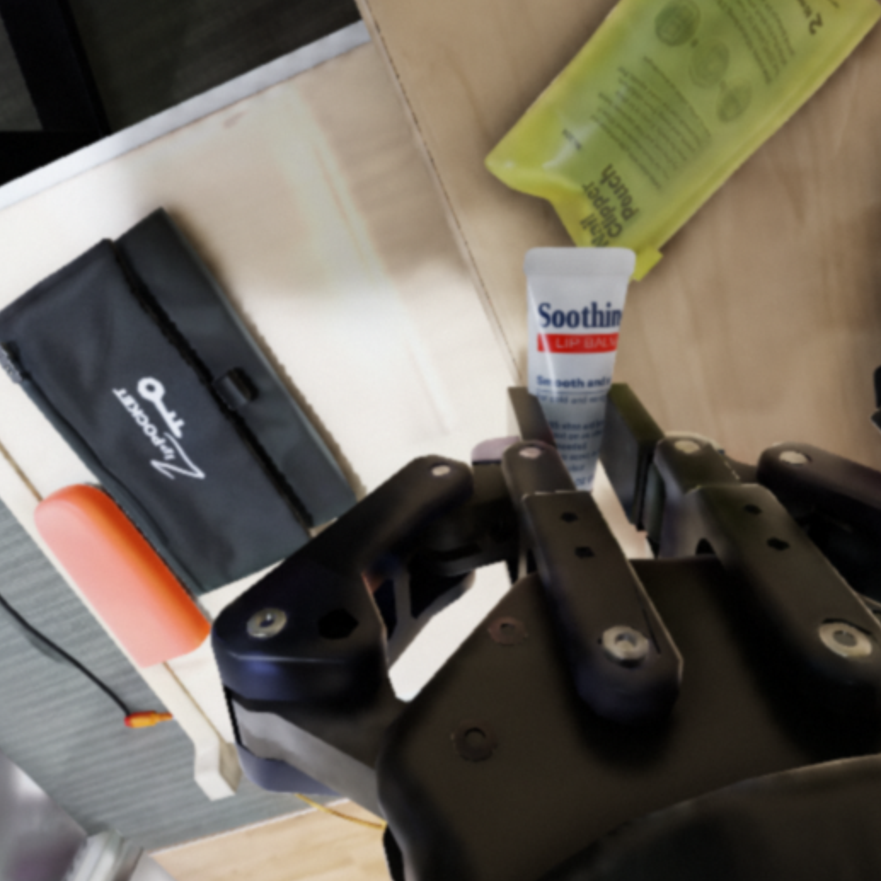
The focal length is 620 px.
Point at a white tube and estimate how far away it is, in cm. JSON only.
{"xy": [564, 312], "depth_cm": 15.3}
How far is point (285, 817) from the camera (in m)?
1.52
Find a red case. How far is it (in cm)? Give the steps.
Location: (142, 616)
Edge pixels: (56, 491), (182, 655)
Span in pixels = √((182 - 56)² + (655 - 491)²) = 207 px
Physical span ≈ 11.5 cm
Distance from the camera = focal length × physical span / span in pixels = 620 × 11.5 / 207 = 34.4 cm
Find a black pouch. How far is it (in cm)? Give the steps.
Location: (181, 452)
Edge pixels: (90, 471), (260, 350)
Span in pixels = √((260 - 90)² + (471 - 350)²) = 209 px
Physical span ≈ 10.3 cm
Distance from the camera = focal length × physical span / span in pixels = 620 × 10.3 / 209 = 30.6 cm
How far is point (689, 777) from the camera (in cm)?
6.5
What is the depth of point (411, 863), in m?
0.06
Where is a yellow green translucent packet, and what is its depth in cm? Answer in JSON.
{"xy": [655, 142], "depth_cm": 17.1}
